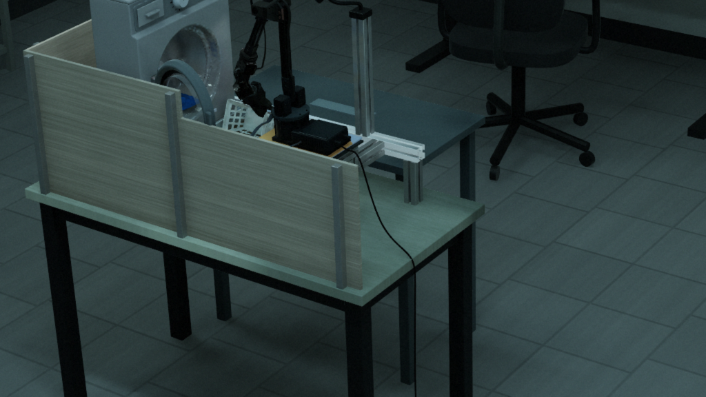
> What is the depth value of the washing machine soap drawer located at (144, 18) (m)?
4.5 m
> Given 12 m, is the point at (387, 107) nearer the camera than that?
yep
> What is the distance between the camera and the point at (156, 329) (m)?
5.7 m
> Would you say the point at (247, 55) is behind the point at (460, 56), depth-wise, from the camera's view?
nope
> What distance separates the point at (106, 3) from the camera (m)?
4.5 m
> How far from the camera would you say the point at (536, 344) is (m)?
5.5 m
